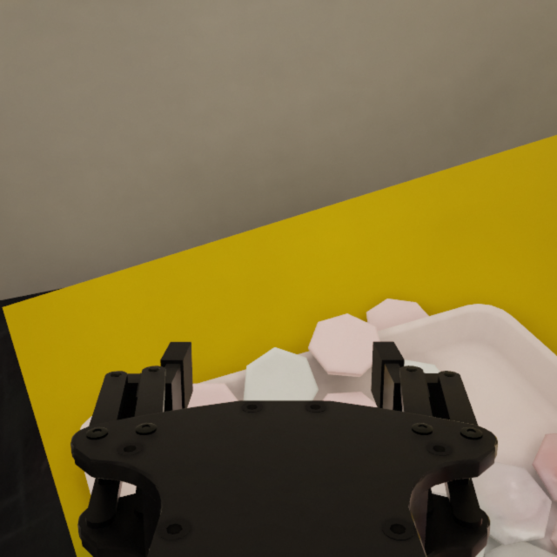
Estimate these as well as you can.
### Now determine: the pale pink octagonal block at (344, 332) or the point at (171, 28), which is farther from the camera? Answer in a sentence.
In this photo, of the pale pink octagonal block at (344, 332) and the point at (171, 28), the more distant one is the point at (171, 28).

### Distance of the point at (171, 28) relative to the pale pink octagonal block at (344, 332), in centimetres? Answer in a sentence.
The direct distance between the pale pink octagonal block at (344, 332) and the point at (171, 28) works out to 124.8 cm.

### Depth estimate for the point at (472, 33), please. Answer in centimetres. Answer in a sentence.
The z-distance from the camera to the point at (472, 33) is 160.8 cm.

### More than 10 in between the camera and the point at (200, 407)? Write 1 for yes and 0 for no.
0

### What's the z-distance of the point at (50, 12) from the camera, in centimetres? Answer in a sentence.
The point at (50, 12) appears at a camera distance of 131.4 cm.

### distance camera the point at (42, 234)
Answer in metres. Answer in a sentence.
The depth of the point at (42, 234) is 1.692 m.

